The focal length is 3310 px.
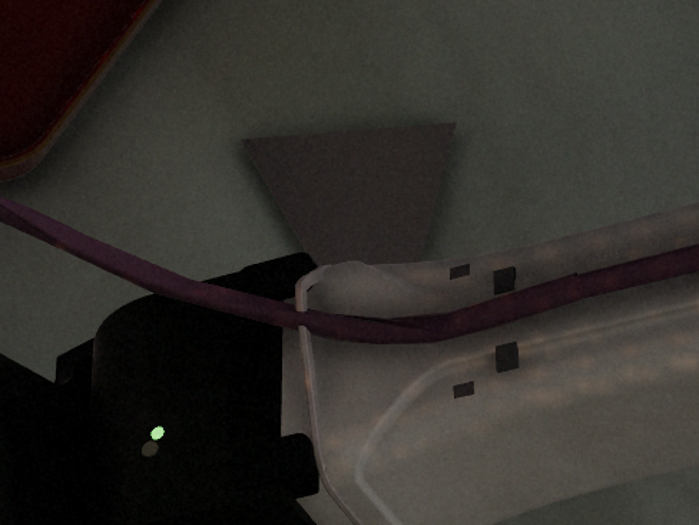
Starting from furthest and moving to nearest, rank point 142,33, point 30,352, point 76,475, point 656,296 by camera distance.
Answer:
1. point 142,33
2. point 30,352
3. point 76,475
4. point 656,296

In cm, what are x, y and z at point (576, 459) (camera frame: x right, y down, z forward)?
(5.4, 4.6, 78.1)

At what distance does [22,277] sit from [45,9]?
12.9cm

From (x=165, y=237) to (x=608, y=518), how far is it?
8.10 inches

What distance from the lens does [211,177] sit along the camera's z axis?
1.291 m

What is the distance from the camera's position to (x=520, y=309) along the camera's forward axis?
2.510 ft

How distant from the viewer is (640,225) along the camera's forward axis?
77.3cm

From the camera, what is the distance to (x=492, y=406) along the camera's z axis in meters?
0.767

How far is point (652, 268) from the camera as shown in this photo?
753mm

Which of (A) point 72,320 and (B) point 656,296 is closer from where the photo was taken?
(B) point 656,296

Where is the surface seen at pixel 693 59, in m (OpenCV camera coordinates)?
(0.138, -0.081, 1.329)

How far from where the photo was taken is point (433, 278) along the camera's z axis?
0.791 m

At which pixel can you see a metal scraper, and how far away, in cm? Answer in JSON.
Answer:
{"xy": [393, 185], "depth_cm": 127.9}

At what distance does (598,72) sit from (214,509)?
1.886ft

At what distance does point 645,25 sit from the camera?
133.8 centimetres

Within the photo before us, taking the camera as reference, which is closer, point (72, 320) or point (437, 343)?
point (437, 343)

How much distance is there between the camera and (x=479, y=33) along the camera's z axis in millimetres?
1334

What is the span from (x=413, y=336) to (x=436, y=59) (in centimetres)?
55.9
